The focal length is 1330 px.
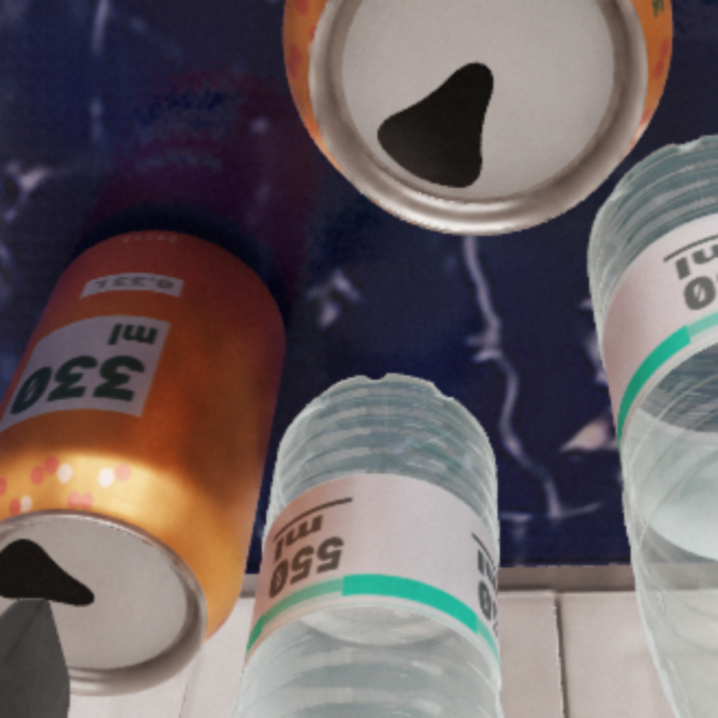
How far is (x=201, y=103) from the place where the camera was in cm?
34.6

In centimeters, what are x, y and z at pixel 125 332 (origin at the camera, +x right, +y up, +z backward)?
(-5.5, 0.6, -31.6)

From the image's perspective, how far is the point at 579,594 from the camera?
1.482 m

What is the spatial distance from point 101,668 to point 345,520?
0.221 ft

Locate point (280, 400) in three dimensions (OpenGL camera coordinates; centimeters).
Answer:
(-2.3, -1.3, -39.7)

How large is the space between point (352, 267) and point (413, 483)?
67mm

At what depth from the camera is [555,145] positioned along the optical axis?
22.3cm

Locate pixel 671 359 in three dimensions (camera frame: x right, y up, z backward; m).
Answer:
(0.063, 0.000, -0.265)

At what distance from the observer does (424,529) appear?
325 mm

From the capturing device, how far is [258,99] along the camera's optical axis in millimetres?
344

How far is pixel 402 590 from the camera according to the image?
30.5cm

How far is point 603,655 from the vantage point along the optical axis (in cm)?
139.9

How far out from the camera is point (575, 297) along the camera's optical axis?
37.1 centimetres

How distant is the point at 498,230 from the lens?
228 mm

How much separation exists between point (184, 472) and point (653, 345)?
103 mm
